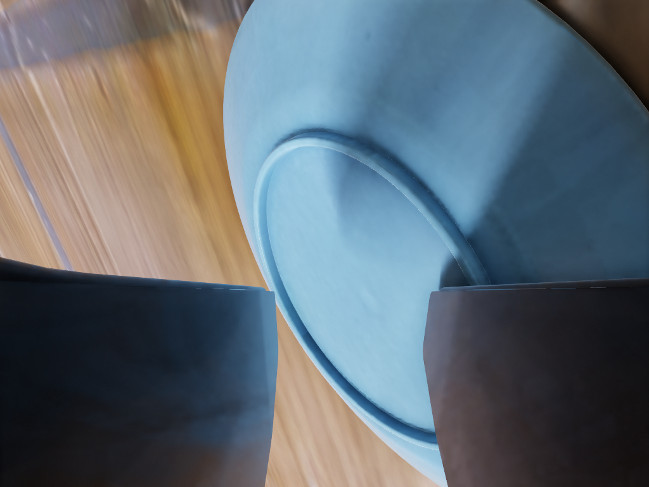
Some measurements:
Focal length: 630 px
<question>Let me check the distance from pixel x=426, y=25 to pixel x=282, y=72. (in metres)</question>
<answer>Around 0.027 m.</answer>
<question>Is pixel x=458, y=78 or is pixel x=502, y=330 the farther one from the camera?</question>
<answer>Pixel x=458, y=78, it's more distant.</answer>
<question>Which of pixel x=282, y=72 and pixel x=603, y=224 is at the greater distance from the camera?</question>
<answer>Pixel x=282, y=72, by depth.</answer>
<question>Camera distance of pixel x=426, y=25 in metres?</question>
<answer>Approximately 0.073 m.</answer>
<question>Pixel x=589, y=177 — depth in metres?</question>
<answer>Around 0.065 m.</answer>
<question>For this image, determine the depth of pixel x=585, y=245. (in metres)</question>
<answer>Looks like 0.068 m.</answer>
<question>Estimate the true distance between pixel x=585, y=245 and pixel x=589, y=177. (in metres)</question>
<answer>The distance is about 0.007 m.</answer>
